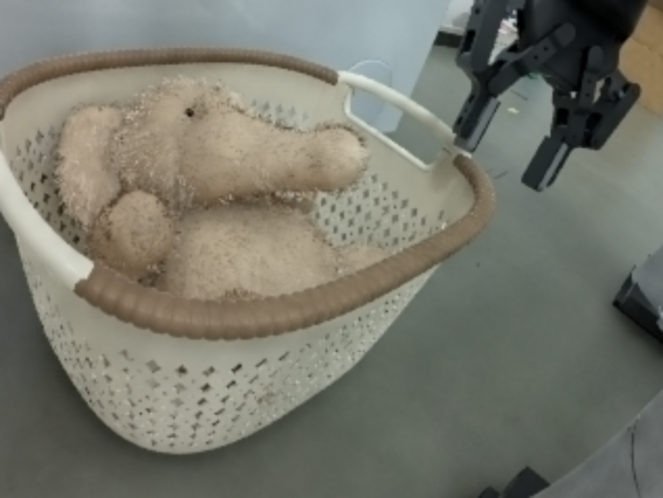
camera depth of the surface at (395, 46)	554 mm
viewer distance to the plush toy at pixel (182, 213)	309 mm
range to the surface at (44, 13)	293 mm
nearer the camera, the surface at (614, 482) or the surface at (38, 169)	The surface at (614, 482)
